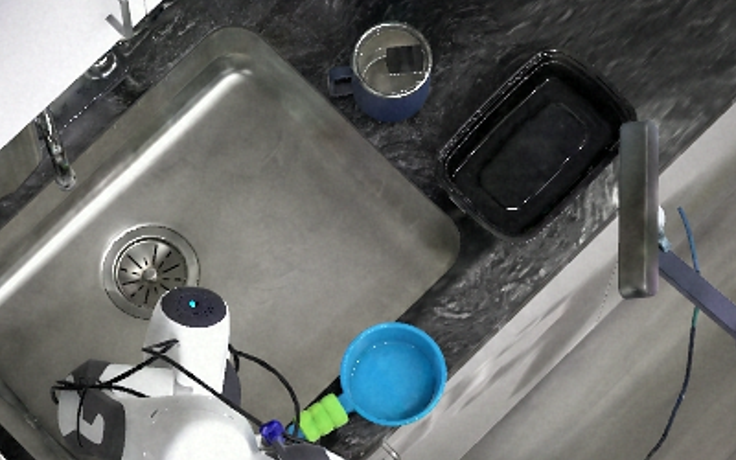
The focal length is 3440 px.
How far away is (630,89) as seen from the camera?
399.1cm

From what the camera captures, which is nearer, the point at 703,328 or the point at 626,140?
the point at 626,140

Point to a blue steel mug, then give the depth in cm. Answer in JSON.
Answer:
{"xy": [367, 103], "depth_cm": 393.5}

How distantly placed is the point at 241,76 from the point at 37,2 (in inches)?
54.63

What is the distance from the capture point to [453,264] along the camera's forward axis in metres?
3.932

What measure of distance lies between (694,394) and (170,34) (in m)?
1.141

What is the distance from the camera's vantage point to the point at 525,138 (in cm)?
397.0

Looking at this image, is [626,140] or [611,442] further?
[611,442]

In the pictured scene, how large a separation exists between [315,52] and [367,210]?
0.217 metres

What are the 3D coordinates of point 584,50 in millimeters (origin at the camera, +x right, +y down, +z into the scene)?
(251, -208, 4002)

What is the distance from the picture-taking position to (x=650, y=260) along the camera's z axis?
10.752ft

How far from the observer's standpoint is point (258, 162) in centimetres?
411.1

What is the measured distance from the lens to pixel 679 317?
189.70 inches

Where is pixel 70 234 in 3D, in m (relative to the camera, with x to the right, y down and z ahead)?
(-0.352, 0.005, 4.082)

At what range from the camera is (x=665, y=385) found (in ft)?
15.723

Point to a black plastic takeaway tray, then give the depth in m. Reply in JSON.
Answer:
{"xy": [543, 102], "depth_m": 3.984}

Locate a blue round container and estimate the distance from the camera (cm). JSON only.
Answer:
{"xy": [403, 365], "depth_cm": 389.7}

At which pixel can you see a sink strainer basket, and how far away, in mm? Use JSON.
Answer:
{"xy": [159, 271], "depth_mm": 4102}

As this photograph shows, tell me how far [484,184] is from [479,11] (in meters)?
0.211

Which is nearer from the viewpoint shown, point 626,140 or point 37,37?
point 37,37

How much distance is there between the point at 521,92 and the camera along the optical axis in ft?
13.023
